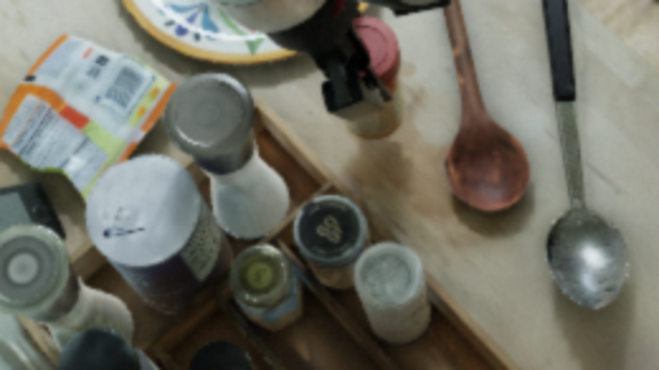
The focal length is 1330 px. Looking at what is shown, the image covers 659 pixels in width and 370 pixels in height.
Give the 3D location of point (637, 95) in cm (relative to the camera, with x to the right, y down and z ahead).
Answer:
(25.4, -7.5, 111.3)

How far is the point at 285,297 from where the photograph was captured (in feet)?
3.324

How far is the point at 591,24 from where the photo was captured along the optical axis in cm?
113.9

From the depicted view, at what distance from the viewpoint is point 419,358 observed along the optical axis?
3.446 ft

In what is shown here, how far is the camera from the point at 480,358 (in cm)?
104.5

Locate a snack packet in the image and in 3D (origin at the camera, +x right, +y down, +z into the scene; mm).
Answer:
(97, 117), at (-198, -57, 1129)

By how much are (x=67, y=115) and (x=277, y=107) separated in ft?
0.594

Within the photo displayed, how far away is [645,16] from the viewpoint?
1.208 metres

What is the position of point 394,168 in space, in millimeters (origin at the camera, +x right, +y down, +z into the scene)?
(54, -14, 1115)

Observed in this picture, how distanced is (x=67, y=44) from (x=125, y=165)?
0.234 m

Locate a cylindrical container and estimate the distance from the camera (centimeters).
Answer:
(181, 257), 96.7 centimeters

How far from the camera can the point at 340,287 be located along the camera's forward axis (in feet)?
3.503

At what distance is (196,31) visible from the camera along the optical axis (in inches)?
45.71

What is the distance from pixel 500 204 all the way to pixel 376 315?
6.46 inches

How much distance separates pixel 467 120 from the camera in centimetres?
110.8
